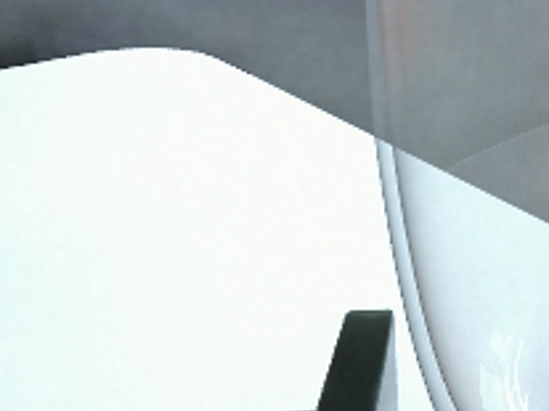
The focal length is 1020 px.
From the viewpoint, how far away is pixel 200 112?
36.1 centimetres

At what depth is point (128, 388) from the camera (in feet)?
0.710

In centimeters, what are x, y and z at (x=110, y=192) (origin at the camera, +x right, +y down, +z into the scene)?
(-4.5, -0.4, 30.6)

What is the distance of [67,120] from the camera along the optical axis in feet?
1.193

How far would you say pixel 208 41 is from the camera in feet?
3.878

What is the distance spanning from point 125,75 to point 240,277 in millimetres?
171

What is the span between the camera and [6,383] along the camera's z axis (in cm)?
22.3

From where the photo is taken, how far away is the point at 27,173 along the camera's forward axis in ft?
1.064

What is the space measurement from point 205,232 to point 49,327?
0.169 ft

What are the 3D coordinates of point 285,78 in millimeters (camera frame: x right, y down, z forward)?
(13, -128, 1047)

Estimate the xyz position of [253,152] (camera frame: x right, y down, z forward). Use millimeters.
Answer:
(-6, -16, 324)

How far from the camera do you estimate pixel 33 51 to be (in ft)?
4.602

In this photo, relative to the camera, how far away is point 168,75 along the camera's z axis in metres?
0.401

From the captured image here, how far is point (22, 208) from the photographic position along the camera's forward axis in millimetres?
302

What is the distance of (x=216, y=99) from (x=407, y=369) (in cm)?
18.3
